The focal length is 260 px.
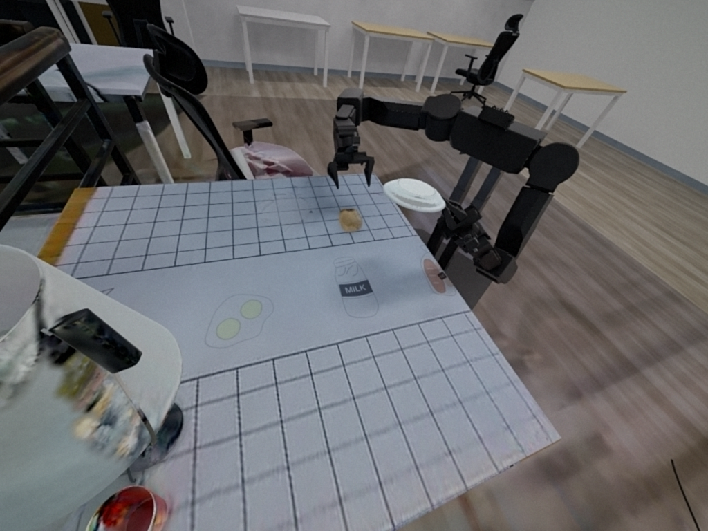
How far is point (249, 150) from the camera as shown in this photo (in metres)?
1.56

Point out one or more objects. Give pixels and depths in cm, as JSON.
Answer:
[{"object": "white plate", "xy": [419, 195], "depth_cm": 58.6}, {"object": "black chair", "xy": [173, 74], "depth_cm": 100.1}]

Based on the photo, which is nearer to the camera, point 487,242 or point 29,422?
point 29,422

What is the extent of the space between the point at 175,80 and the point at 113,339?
1068 mm

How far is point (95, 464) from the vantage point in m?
0.23

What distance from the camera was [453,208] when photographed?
632 mm

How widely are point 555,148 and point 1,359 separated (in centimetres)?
106.8

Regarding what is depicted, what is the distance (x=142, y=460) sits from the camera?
0.39 meters

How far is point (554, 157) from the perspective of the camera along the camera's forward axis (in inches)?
29.61

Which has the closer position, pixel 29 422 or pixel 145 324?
pixel 29 422

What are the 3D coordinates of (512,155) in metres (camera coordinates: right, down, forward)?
(0.499, -0.347, 0.815)

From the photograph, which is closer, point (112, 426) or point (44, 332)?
point (44, 332)

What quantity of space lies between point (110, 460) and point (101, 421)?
0.160 ft

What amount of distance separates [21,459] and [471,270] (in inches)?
65.97

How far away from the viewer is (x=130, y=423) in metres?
0.25

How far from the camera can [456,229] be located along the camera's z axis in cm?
66.9

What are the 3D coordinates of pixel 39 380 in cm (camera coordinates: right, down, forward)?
(-22.1, 8.1, 18.2)

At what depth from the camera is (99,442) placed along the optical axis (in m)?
0.23
